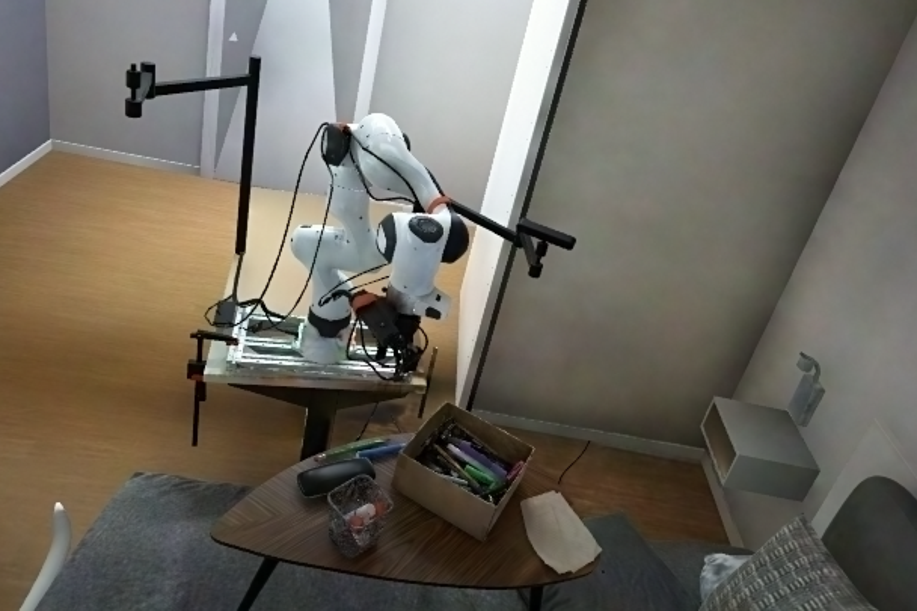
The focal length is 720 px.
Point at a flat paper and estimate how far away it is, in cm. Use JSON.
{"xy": [561, 546], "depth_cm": 148.3}
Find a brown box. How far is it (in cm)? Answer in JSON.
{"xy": [418, 482], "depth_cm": 146.3}
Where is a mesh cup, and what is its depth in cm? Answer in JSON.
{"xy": [346, 542], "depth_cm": 131.8}
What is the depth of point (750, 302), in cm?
293.7
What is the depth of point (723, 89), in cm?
253.7
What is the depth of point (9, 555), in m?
2.128
